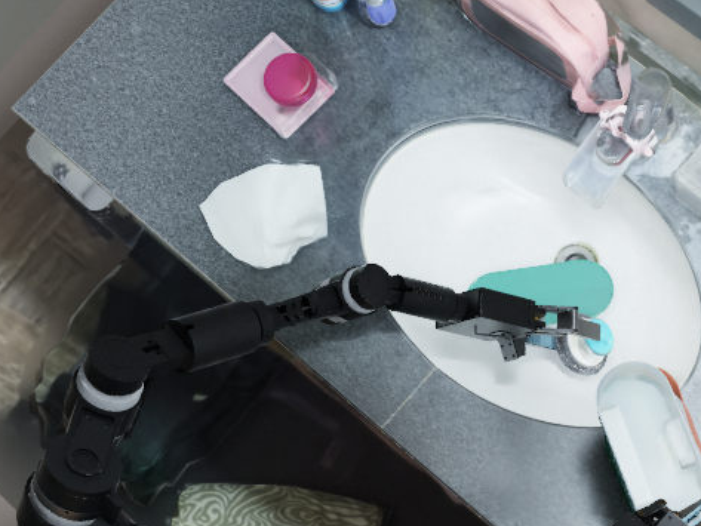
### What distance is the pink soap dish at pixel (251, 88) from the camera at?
2.80 meters

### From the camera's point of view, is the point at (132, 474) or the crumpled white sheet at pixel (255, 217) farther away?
the point at (132, 474)

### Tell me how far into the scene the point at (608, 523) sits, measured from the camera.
2.55 meters

